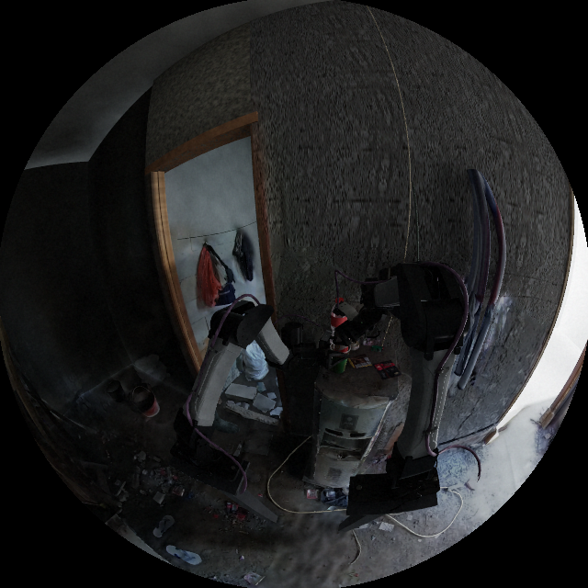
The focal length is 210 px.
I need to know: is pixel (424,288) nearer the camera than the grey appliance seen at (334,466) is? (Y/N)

Y

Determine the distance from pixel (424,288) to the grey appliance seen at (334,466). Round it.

104 cm

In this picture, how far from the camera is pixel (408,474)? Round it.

21 cm

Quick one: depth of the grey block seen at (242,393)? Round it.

191 cm

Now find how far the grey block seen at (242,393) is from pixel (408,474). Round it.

199 cm

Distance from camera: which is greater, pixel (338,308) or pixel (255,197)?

pixel (255,197)

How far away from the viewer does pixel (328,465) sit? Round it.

79 cm

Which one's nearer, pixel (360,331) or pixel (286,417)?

pixel (360,331)

